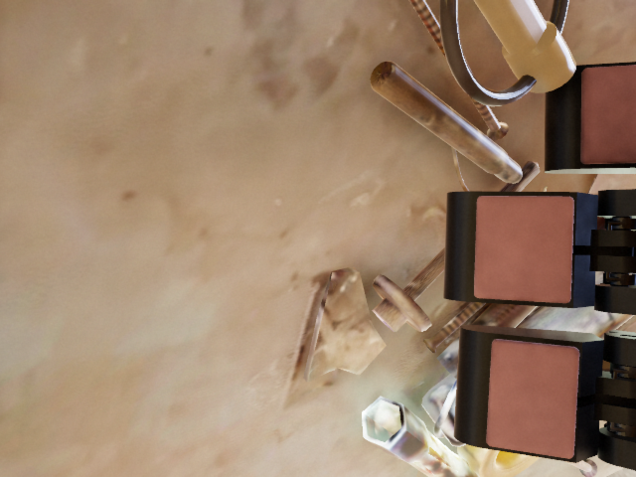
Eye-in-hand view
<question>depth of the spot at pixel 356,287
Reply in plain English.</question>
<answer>Measured from the camera, the spot at pixel 356,287 is 0.180 metres away.</answer>
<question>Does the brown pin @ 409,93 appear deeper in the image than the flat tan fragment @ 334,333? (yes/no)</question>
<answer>No</answer>
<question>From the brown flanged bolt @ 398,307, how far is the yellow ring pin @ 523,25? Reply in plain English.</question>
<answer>Measured point to point, the brown flanged bolt @ 398,307 and the yellow ring pin @ 523,25 are 0.081 metres apart.</answer>
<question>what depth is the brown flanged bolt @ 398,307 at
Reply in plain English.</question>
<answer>The photo places the brown flanged bolt @ 398,307 at a depth of 0.174 metres.</answer>
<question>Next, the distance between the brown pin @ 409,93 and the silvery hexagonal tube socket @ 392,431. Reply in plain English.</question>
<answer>Taking depth into account, the brown pin @ 409,93 and the silvery hexagonal tube socket @ 392,431 are 0.146 metres apart.</answer>
